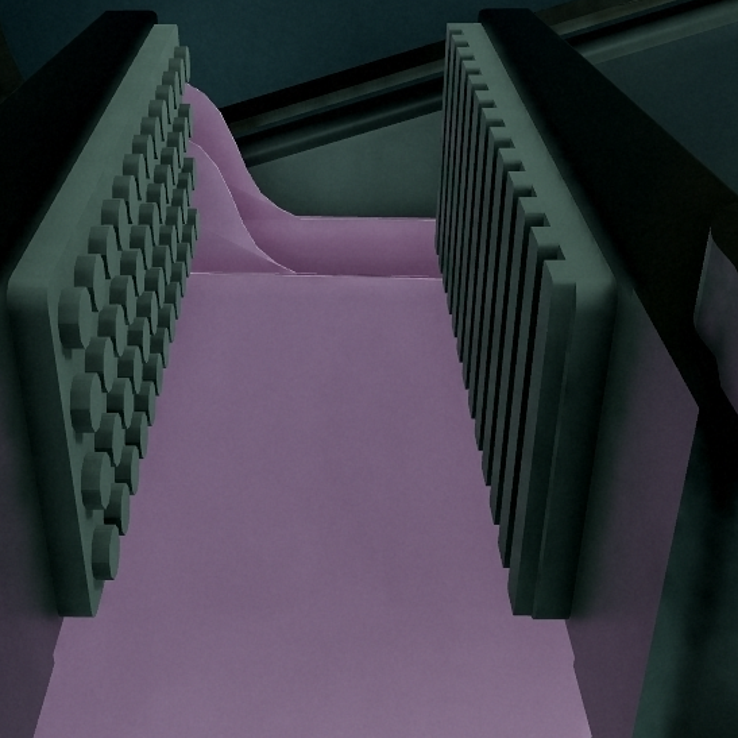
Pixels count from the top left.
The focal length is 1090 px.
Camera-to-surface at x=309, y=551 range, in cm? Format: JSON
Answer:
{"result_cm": 14.7}
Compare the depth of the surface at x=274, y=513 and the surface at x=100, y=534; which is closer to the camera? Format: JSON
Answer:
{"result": "surface at x=100, y=534"}
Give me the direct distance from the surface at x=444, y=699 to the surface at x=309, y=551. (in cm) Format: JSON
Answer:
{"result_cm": 2.9}
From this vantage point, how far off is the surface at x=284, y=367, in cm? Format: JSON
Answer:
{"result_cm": 14.0}
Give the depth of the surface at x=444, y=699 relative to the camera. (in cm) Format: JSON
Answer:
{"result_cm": 15.4}
